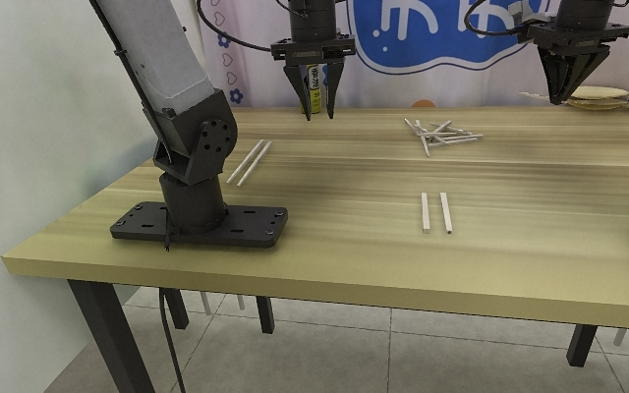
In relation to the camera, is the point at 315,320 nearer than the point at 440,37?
No

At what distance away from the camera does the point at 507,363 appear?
1144mm

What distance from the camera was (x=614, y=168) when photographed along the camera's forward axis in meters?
0.550

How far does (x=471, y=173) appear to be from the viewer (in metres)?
0.568

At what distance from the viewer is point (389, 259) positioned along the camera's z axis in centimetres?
40.9

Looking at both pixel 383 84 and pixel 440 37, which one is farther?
pixel 383 84

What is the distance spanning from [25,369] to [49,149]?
281 mm

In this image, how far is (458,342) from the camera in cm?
121.9

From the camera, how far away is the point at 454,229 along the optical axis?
0.449m

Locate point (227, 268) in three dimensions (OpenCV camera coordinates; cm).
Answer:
(-9.0, 7.5, 41.5)

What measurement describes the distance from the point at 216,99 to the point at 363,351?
1020mm

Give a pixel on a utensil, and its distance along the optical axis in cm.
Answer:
(593, 93), 75.3 cm

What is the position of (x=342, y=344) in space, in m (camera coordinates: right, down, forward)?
(0.087, 0.457, 1.244)

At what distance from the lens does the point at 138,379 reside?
2.048ft

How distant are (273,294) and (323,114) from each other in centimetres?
53.9

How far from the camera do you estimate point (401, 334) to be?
1262 millimetres

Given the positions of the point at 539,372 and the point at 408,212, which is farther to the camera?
the point at 539,372

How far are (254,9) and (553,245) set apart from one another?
0.737 metres
